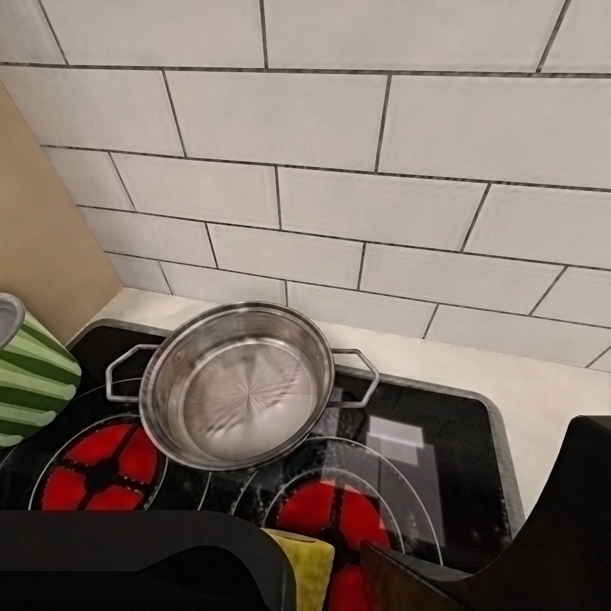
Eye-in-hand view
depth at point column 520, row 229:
14 centimetres.
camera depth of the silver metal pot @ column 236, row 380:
18 centimetres.
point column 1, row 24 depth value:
13 centimetres.
